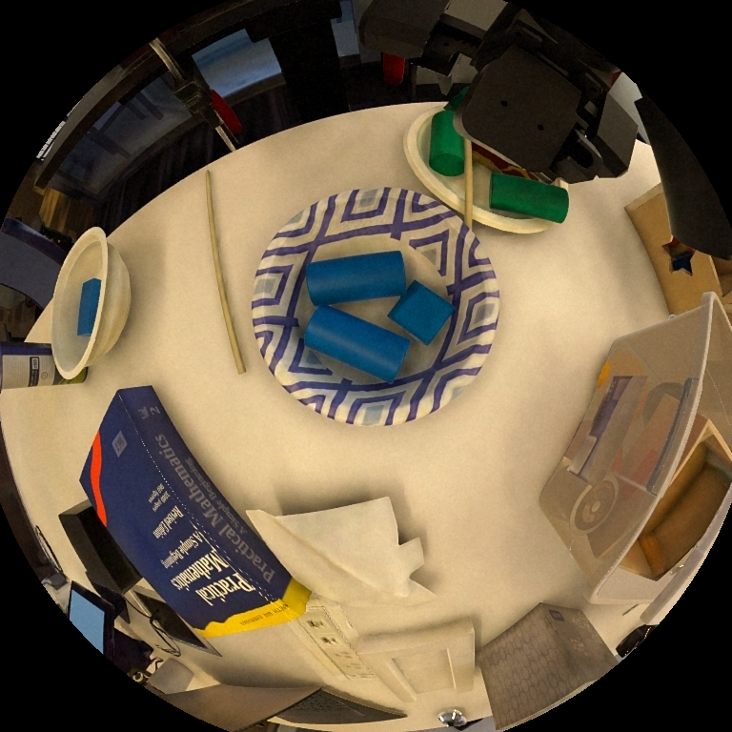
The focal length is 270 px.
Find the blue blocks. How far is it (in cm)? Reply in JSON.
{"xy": [387, 266], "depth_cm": 15.1}
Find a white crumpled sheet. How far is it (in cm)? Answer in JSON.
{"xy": [355, 544], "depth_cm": 15.2}
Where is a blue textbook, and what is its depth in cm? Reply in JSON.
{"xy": [130, 494], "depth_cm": 15.8}
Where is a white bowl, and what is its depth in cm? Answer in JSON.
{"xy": [116, 292], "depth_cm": 16.2}
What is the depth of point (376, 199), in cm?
14.7
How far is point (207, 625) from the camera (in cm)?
15.4
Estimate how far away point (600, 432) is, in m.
0.137
